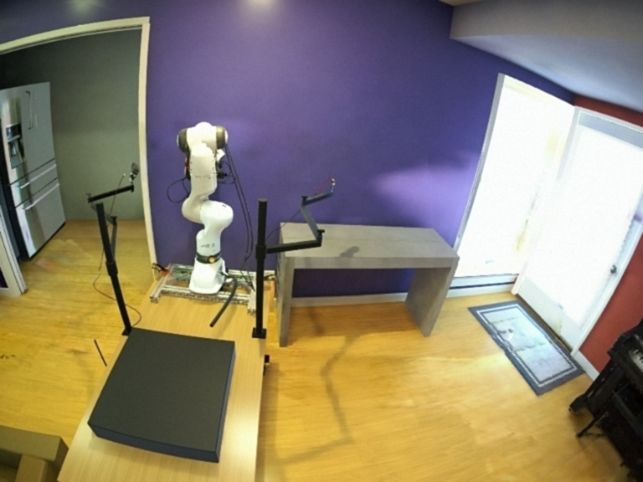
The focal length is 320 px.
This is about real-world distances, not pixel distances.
Measured point to point, pixel [293, 342] and pixel [403, 315] are 100 cm apart.
Looking at pixel [293, 342] and pixel [342, 389], the camera sits closer to pixel [342, 389].
Measured from the camera, the farther of pixel [211, 382] and pixel [403, 315] is pixel [403, 315].
Between pixel [211, 382] and pixel [166, 248], the distance is 145 cm.
The estimated depth of pixel [267, 34] from the camera is 161 cm.
Pixel [166, 248] lies at roughly 213 cm from the camera.
